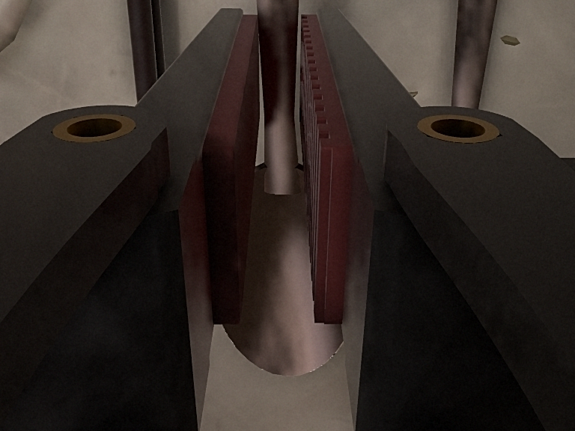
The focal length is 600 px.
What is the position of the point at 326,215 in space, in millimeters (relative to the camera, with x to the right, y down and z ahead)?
(4, 0, 61)

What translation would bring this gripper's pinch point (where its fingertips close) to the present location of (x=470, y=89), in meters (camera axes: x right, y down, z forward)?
(0.042, 0.001, 0.014)

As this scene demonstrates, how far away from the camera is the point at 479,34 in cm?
13.0

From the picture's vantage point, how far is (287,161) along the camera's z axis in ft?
0.41

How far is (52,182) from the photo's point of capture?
0.04 metres

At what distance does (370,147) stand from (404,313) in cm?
1.6

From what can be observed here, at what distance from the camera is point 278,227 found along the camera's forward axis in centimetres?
14.2

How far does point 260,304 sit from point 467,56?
0.08 m

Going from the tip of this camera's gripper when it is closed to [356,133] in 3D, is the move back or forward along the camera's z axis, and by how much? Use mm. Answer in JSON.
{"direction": "back", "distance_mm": 62}

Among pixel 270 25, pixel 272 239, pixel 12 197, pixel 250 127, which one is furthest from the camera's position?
pixel 272 239

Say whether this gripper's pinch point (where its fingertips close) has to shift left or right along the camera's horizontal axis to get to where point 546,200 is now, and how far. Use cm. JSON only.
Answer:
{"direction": "right", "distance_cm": 1.7}

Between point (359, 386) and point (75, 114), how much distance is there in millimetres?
33

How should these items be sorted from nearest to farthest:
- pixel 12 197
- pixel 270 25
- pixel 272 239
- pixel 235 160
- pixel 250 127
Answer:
pixel 12 197 → pixel 235 160 → pixel 250 127 → pixel 270 25 → pixel 272 239

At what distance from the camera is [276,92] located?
11.7cm

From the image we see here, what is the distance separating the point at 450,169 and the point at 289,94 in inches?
3.20

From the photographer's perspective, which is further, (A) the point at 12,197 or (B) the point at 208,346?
(B) the point at 208,346

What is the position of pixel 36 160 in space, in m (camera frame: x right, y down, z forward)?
(-0.017, -0.004, 0.040)

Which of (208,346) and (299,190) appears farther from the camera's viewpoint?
(299,190)

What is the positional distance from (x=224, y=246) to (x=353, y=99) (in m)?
0.02

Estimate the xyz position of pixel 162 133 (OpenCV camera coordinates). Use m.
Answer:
(-0.009, -0.006, 0.045)

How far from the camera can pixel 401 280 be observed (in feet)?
0.15

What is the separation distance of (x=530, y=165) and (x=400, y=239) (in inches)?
0.40

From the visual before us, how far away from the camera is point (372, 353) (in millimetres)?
50

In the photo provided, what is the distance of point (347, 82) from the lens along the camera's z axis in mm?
73

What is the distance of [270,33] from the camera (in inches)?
4.42

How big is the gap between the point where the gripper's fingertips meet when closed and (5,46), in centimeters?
8.8

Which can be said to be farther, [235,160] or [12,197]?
[235,160]
